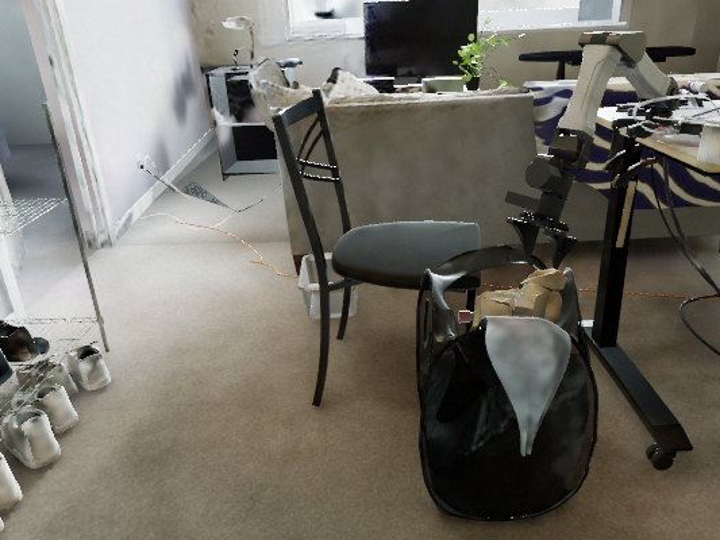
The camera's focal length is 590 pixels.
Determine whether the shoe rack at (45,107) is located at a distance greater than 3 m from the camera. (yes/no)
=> no
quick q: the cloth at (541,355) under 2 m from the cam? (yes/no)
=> yes
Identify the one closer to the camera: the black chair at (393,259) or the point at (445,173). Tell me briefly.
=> The black chair at (393,259).
